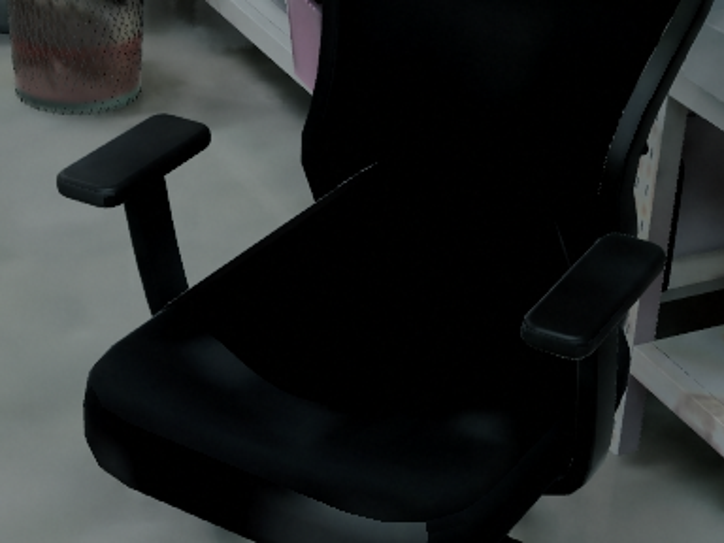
the spot at (140,504) camera distance (meters): 2.42
deeper object, the chair at pixel (430,246) vs the spot at (293,100): spot at (293,100)
nearer the camera, the spot at (57,140) or the spot at (247,440): spot at (247,440)
range to the spot at (551,178) (meters): 2.02
the spot at (197,293) depth estimate (meters): 2.03
